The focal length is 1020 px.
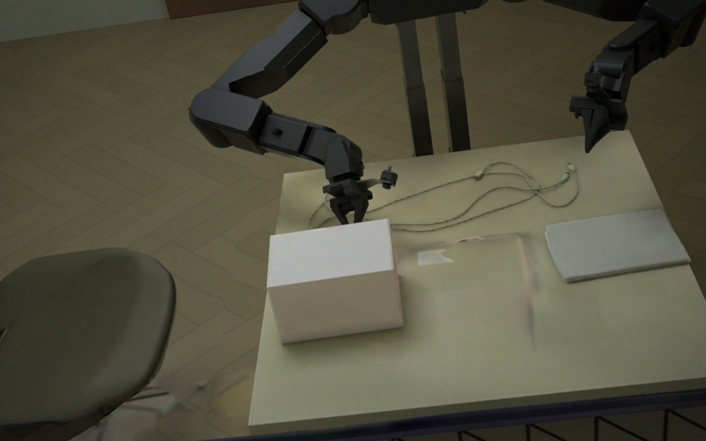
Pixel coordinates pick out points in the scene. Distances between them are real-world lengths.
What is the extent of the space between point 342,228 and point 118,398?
674 mm

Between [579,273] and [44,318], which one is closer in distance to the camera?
[579,273]

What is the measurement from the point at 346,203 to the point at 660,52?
720mm

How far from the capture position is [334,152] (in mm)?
2017

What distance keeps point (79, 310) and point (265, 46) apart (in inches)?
32.32

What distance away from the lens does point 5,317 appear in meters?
2.517

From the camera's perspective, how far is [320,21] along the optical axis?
7.112 feet

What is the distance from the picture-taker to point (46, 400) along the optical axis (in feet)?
7.246

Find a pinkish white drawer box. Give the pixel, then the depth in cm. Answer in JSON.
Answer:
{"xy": [326, 295], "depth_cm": 180.7}

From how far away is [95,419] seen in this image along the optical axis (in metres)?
2.182

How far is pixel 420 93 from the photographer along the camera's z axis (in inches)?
96.73

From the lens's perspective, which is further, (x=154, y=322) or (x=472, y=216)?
(x=154, y=322)

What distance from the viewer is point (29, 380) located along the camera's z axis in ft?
7.528

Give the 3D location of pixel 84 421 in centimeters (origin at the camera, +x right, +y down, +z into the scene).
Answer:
(-57.3, 43.0, 217.1)

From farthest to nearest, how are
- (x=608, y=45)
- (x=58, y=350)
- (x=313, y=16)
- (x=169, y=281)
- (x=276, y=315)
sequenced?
(x=169, y=281), (x=58, y=350), (x=313, y=16), (x=608, y=45), (x=276, y=315)

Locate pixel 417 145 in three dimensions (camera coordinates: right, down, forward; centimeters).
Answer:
(16.0, -18.6, 253.5)

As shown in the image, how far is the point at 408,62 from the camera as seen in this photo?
241.1cm

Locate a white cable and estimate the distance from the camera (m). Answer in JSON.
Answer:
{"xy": [563, 178], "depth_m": 2.158}

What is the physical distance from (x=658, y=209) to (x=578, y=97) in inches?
11.07
